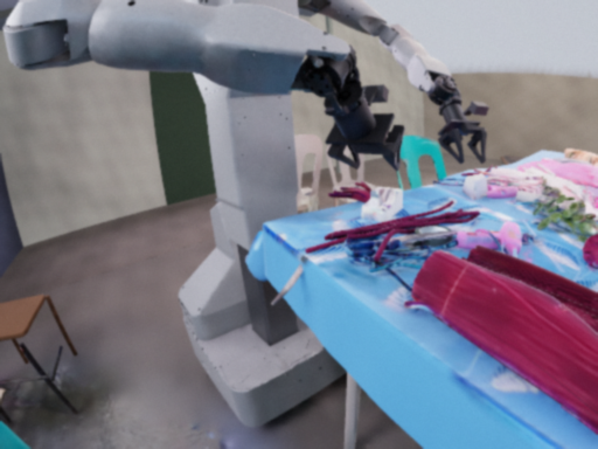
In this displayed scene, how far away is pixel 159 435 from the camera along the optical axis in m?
0.806

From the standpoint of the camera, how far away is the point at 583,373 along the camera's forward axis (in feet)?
0.406

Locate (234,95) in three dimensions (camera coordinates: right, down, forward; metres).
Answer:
(-0.149, -0.297, 0.654)

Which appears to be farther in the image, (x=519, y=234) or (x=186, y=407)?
(x=186, y=407)

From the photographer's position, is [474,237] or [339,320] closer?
[339,320]

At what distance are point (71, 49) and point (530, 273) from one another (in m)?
0.630

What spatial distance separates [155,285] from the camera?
181.9 centimetres

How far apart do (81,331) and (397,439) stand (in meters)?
1.625

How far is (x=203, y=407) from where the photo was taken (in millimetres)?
943

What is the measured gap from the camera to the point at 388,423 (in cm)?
83.1

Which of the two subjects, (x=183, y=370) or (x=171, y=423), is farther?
(x=183, y=370)

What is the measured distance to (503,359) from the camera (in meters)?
0.185

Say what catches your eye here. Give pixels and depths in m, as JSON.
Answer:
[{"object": "green leaves", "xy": [567, 218], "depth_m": 0.408}, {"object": "dark blue cord", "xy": [386, 267], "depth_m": 0.363}, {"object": "dark red strands", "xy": [404, 230], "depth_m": 0.453}]

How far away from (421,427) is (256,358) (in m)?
0.716

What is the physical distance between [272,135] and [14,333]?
3.864ft

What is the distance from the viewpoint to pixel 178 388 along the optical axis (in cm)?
102.5

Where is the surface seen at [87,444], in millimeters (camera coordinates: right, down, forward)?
(-754, 783, 706)

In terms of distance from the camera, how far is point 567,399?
0.425ft
